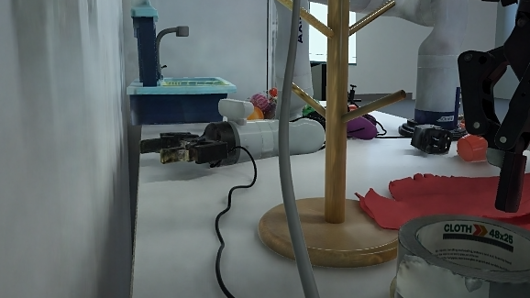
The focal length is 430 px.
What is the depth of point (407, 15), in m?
1.004
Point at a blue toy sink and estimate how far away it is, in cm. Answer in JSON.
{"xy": [204, 108], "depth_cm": 119.9}
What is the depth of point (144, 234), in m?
0.472
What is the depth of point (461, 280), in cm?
24.4
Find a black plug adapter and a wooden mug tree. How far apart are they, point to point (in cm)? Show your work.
Black plug adapter: pixel (425, 138), depth ≈ 83.7 cm
Wooden mug tree: pixel (332, 246), depth ≈ 41.4 cm
Gap across the image ≈ 24.2 cm
Depth gap = 83.7 - 41.4 = 42.3 cm
Distance = √(gap across the image² + depth gap²) = √(24.2² + 42.3²) = 48.7 cm
